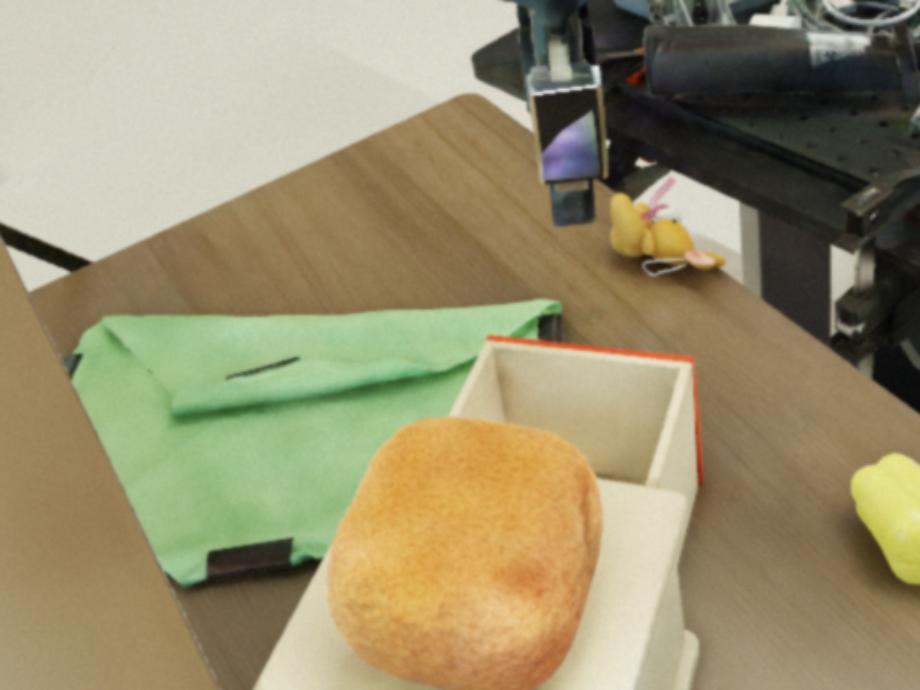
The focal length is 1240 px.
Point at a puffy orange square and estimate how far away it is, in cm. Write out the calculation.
Location: (496, 597)
Edge pixels: (434, 688), (494, 421)
Span in the image = sqrt((494 - 434)^2 + (688 - 421)^2) = 274 px
Real span ≈ 10.4 cm
Distance = focal length * real span / span in the image = 1240 * 10.4 / 274 = 47.1 cm
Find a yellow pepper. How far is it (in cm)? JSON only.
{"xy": [913, 501], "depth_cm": 59.9}
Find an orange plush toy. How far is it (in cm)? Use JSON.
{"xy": [664, 236], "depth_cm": 81.4}
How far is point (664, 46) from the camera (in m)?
0.922
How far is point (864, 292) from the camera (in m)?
0.805
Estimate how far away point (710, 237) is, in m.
1.947
